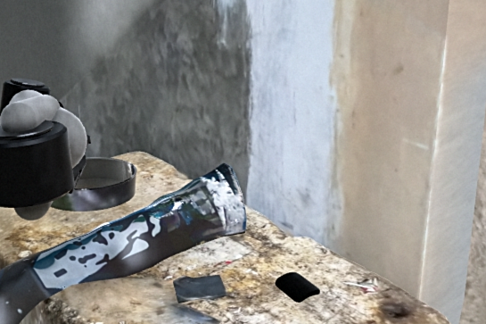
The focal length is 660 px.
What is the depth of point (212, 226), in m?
1.084
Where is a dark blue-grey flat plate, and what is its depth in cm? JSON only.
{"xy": [208, 289], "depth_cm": 95.2}
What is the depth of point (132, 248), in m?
1.003
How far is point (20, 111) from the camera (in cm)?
61.7
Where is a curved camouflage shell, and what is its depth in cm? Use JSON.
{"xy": [141, 249], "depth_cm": 100.8}
